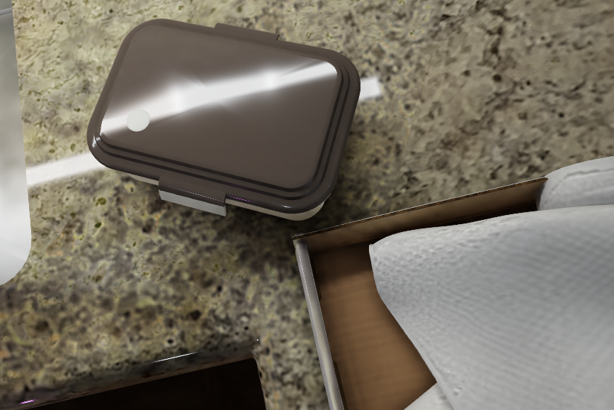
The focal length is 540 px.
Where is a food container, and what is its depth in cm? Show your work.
Location: (209, 117)
Opposite edges: (104, 85), (344, 150)
Span in pixels = √((344 - 104)² + (150 - 85)²) = 249 px
True span ≈ 18.1 cm
Depth = focal length × true span / span in pixels = 540 × 18.1 / 249 = 39.3 cm
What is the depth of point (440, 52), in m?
0.45
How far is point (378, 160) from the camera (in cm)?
42.4
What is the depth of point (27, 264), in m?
0.44
